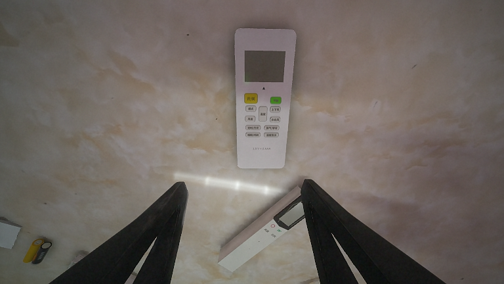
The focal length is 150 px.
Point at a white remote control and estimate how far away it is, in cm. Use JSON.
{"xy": [258, 69], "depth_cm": 13.8}
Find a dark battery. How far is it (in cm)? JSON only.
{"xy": [37, 258], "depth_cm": 21.8}
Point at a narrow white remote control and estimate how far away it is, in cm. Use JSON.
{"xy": [231, 251], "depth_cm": 20.9}
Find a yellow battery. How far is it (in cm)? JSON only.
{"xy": [33, 247], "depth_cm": 21.2}
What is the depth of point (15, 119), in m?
0.165
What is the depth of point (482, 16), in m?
0.142
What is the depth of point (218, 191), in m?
0.200
